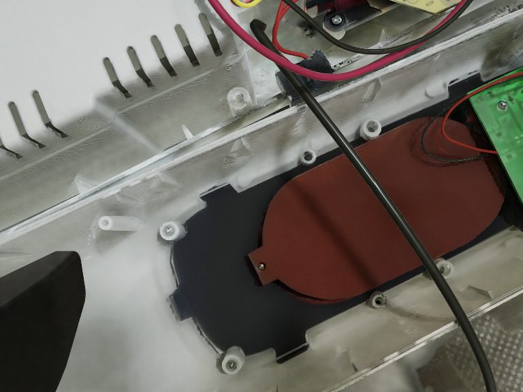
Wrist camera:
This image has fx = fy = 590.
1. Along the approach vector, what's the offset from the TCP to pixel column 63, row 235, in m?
Around 0.115 m forward.
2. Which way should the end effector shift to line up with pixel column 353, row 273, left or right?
Right, as far as I can tell.
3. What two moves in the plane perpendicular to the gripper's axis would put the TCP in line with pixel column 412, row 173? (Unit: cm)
The gripper should go 5.2 cm to the right and 3.3 cm down.
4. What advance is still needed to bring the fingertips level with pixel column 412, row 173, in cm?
14.2 cm in the pointing direction.
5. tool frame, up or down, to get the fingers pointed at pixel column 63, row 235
It's down in the gripper's frame.
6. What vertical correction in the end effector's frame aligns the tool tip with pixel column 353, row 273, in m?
For the arm to point straight at pixel column 353, row 273, its up/down shift in the gripper's frame is 0.072 m down.
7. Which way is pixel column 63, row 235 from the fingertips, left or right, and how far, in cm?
Roughly 9.2 cm to the left.
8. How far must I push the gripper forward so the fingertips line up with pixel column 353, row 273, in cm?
12.3 cm in the pointing direction.
